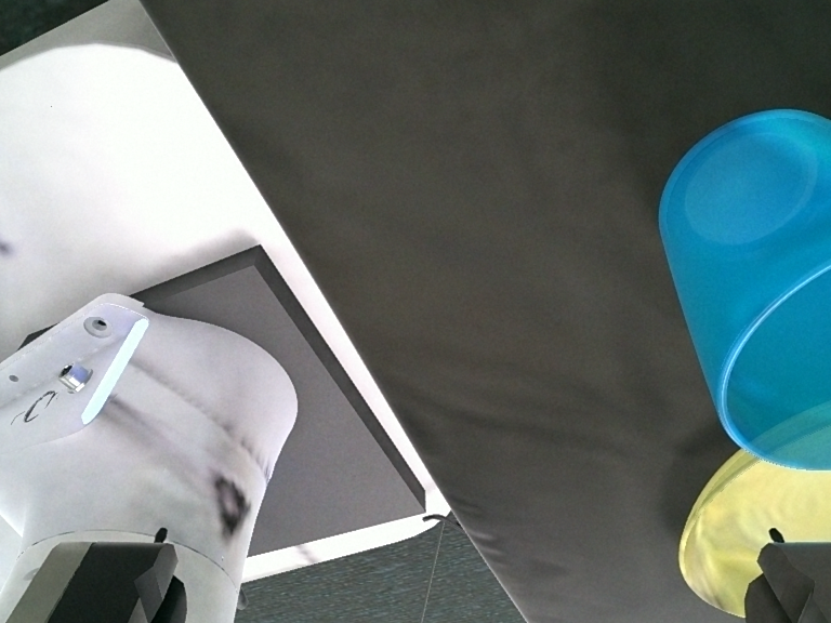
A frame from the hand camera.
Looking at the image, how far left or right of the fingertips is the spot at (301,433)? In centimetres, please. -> Left: 8.9 centimetres.
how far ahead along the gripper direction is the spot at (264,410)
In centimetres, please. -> 26.0 centimetres.
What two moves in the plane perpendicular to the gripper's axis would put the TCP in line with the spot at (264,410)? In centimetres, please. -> Left: 10.1 centimetres, down: 16.4 centimetres.
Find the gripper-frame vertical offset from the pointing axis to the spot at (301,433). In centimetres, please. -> Down: 21.8 centimetres.
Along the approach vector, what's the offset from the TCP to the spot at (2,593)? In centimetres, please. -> 13.3 centimetres.
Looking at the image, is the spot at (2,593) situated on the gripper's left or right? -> Left.
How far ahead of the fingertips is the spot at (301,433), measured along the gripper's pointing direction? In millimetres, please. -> 305 millimetres.
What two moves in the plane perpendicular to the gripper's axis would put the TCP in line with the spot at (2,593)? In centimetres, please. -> Left: 19.3 centimetres, down: 17.2 centimetres.
